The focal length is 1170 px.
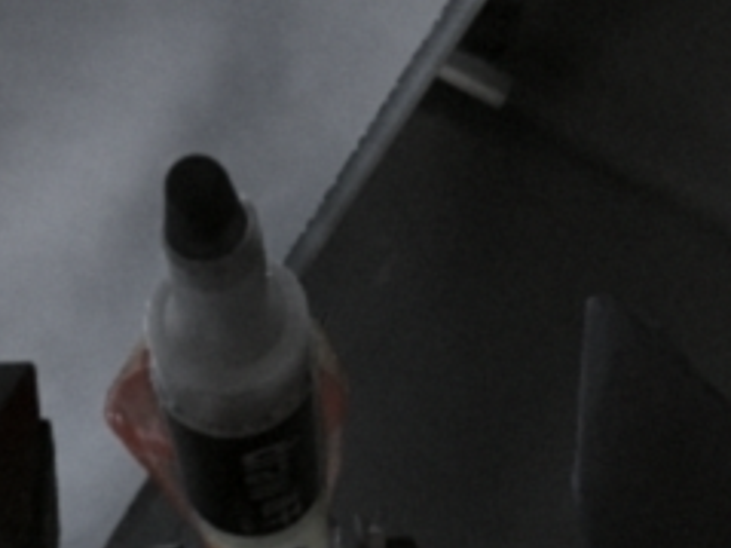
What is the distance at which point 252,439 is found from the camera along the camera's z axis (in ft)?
0.326

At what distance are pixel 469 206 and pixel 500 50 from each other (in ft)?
0.857

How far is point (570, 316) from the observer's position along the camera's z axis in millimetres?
1388

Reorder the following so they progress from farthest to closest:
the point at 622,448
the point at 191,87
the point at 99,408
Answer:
the point at 99,408 > the point at 191,87 > the point at 622,448

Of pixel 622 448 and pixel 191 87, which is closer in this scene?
pixel 622 448

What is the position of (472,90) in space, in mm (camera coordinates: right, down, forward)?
(97, -169, 1063)

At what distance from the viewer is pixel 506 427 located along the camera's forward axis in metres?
1.574

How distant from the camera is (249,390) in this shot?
92 mm

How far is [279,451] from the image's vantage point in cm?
10.5

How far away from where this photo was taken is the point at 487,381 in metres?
1.517

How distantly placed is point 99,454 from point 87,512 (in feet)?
0.260

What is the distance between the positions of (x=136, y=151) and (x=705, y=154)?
3.208ft

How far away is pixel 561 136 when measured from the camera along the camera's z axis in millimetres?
1200

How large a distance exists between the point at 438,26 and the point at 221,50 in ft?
0.300

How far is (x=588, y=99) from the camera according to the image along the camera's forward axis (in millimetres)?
1157

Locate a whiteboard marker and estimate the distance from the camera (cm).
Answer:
(255, 503), 11.4 cm

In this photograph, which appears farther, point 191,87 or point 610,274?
point 610,274

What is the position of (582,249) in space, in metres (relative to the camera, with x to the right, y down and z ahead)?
(0.239, -0.029, 1.305)
